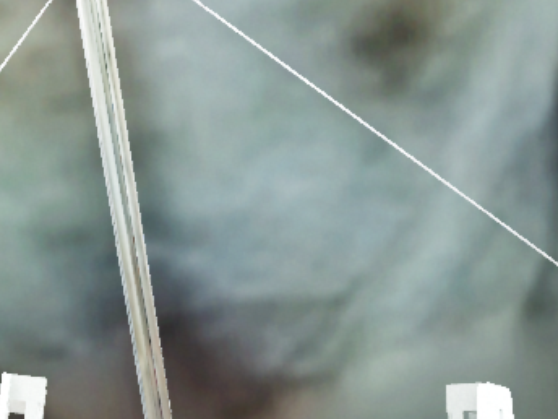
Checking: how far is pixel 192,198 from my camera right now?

Measured from the camera, pixel 192,198 is 4.3 ft away.

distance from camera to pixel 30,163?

Seen from the camera, pixel 30,163 lies at a depth of 4.1 ft.

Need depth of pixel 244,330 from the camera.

In camera coordinates, pixel 244,330 has a depth of 4.5 ft.

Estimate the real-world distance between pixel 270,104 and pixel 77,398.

Taking depth into account, pixel 270,104 and pixel 77,398 are 1.0 ft apart.

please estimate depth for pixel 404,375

The estimated depth of pixel 404,375 from the camera is 4.7 ft.

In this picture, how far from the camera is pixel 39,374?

Pixel 39,374 has a depth from the camera of 4.3 ft.

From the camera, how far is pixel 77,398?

The depth of pixel 77,398 is 4.4 ft.

